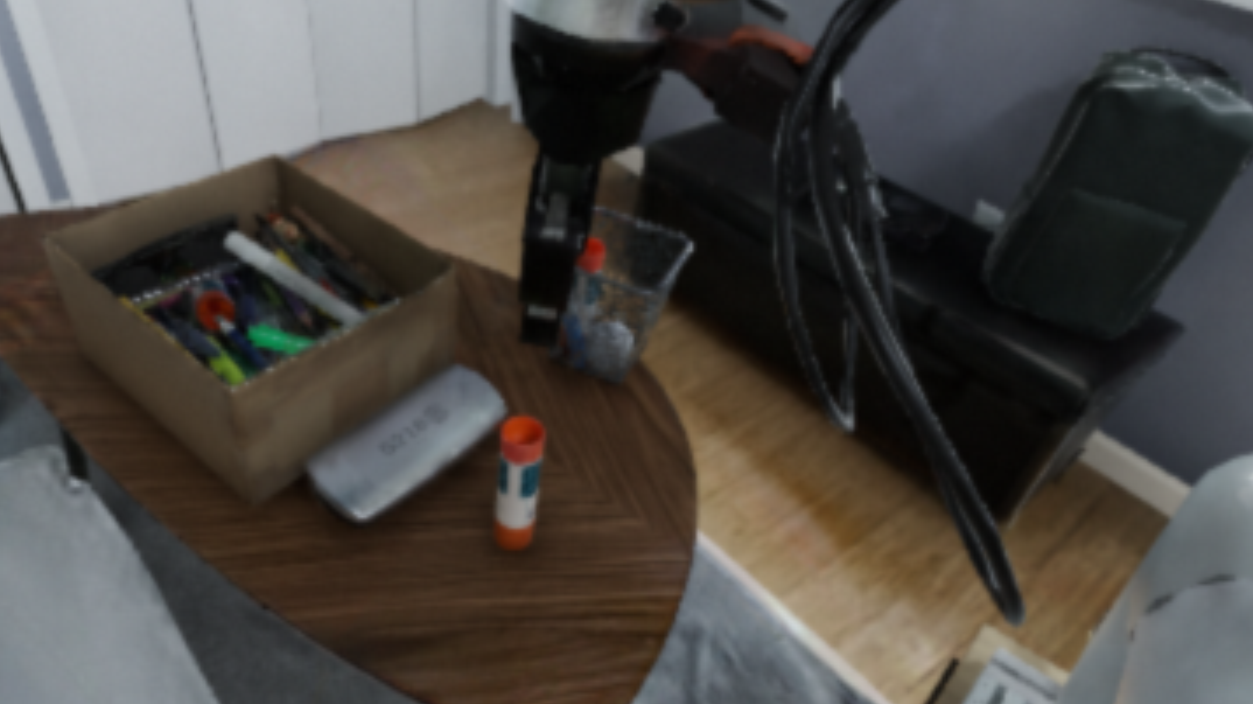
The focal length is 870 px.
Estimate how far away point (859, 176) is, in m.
0.341
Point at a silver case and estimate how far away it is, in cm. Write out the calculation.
Location: (428, 436)
Endpoints: (381, 408), (431, 483)
Size in the image = sqrt((431 - 381)**2 + (483 - 408)**2) = 90 px
Physical size ~ 6.7 cm
Distance from the camera = focal length * physical size / size in the image = 870 * 6.7 / 90 = 64.8 cm
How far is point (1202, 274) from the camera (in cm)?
178.6
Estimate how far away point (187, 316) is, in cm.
68.6
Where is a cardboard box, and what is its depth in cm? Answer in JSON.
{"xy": [194, 404], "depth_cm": 58.0}
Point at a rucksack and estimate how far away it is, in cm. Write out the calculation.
Location: (1083, 197)
Endpoints: (1050, 143), (1197, 241)
Size in the image = sqrt((1197 - 1050)**2 + (241 - 143)**2) = 177 px
Physical size ~ 31.5 cm
Distance from the camera = focal length * physical size / size in the image = 870 * 31.5 / 177 = 154.8 cm
